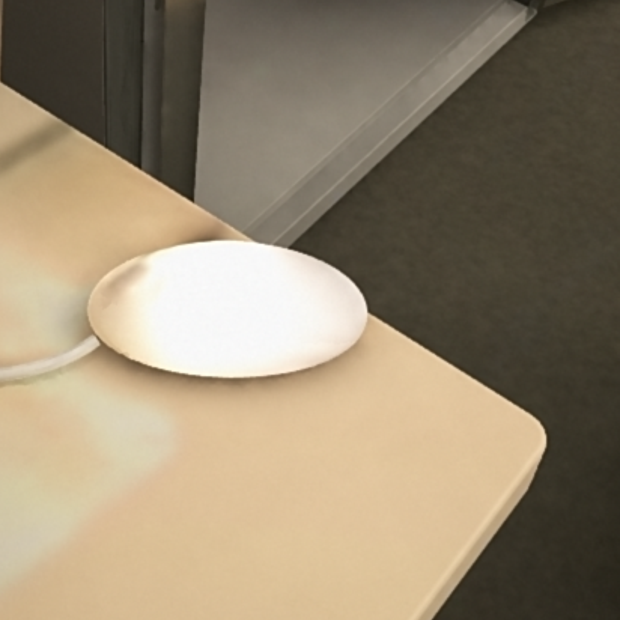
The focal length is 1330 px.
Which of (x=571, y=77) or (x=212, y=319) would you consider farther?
(x=571, y=77)

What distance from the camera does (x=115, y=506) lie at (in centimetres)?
39.1

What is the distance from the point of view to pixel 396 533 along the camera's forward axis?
39.6 centimetres

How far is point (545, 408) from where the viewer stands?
4.864 ft

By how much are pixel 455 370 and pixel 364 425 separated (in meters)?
0.038

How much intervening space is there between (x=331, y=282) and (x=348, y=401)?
39 millimetres

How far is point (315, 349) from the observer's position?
42.5 centimetres

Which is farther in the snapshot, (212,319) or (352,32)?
(352,32)

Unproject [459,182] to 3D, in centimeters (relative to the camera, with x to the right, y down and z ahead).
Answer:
(19.1, -16.2, 169.3)

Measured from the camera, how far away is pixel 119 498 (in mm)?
393

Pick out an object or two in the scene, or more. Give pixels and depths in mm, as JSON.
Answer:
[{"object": "white mouse", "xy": [149, 318], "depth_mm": 416}]

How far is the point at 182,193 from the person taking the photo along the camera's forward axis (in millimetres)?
589

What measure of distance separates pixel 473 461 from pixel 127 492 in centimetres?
10.6

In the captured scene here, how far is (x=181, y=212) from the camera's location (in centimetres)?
46.8

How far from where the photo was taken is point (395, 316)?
60.73 inches

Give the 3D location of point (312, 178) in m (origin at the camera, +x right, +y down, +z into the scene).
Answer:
(0.003, -0.159, 1.598)

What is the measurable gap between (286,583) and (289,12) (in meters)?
1.465

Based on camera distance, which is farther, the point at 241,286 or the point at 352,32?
the point at 352,32
